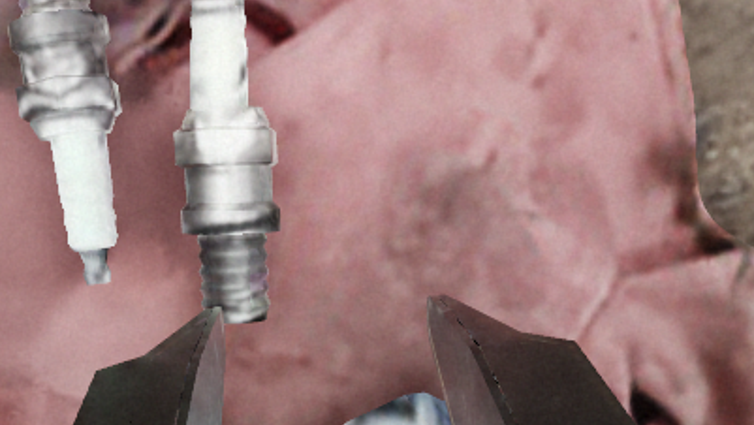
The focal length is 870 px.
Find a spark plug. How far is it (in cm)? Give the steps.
Position in the image: (64, 113)
Edges: (18, 113), (120, 97)
Apparent size = √((120 − 18)² + (113 − 97)²) = 103 px
Real size ≈ 2.1 cm
Distance = focal length × real size ÷ apparent size = 870 × 2.1 ÷ 103 = 17.7 cm
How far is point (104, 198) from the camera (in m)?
0.180
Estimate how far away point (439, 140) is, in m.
0.191
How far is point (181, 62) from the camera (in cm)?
18.6
